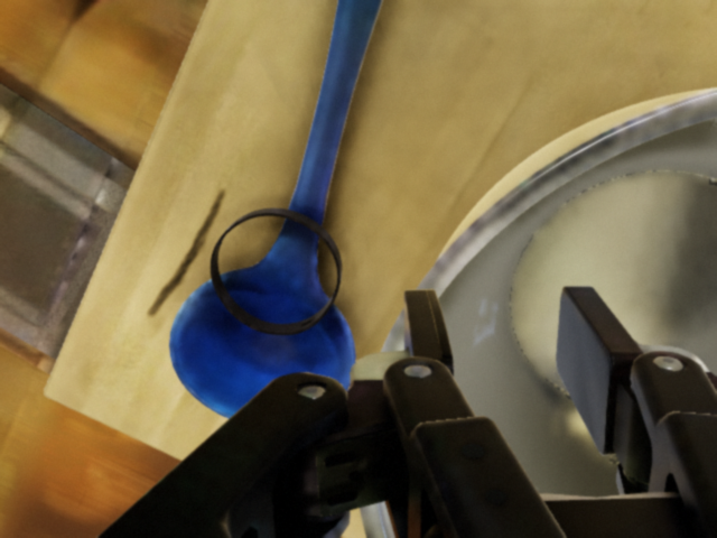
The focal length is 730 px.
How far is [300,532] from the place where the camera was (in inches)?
4.70

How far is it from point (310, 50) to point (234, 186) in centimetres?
7.4

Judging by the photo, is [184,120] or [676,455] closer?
[676,455]

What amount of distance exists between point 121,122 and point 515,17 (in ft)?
3.638

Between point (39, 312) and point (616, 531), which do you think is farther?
point (39, 312)

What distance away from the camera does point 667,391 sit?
0.115m

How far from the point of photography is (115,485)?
1.631 metres

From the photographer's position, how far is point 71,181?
133.7 cm

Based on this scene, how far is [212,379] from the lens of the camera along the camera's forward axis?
1.118 feet

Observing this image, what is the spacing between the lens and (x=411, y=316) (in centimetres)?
15.1

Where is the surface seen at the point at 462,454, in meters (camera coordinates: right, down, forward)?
(0.013, 0.024, 0.094)

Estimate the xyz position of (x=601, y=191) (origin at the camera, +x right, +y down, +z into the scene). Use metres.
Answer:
(0.111, -0.036, 0.331)

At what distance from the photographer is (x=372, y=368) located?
5.38 inches

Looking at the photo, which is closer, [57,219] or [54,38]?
[54,38]

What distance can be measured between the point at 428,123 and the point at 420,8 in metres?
0.049

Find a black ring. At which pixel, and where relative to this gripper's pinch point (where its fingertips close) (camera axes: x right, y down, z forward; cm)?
(288, 214), offset (-6.4, -3.8, 15.7)

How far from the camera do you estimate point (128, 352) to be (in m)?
0.389

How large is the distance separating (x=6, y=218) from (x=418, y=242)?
4.086ft
